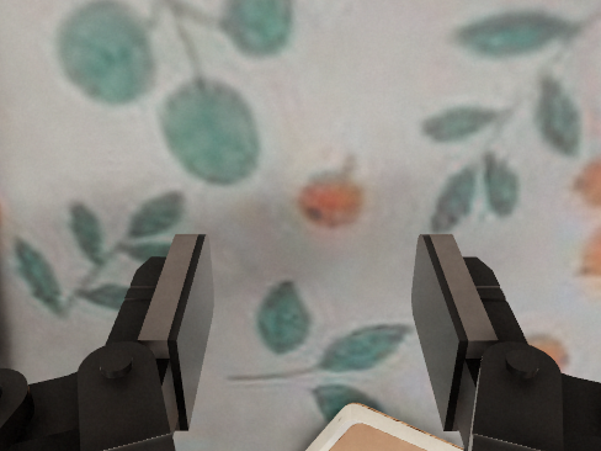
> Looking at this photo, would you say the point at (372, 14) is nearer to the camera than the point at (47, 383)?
no
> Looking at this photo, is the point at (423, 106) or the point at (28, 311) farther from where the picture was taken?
point at (28, 311)
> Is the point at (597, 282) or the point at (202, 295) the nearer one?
point at (202, 295)
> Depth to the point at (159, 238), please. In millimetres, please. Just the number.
218
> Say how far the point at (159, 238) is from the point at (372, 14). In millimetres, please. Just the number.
103
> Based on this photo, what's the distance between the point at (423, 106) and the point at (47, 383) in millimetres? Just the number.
133
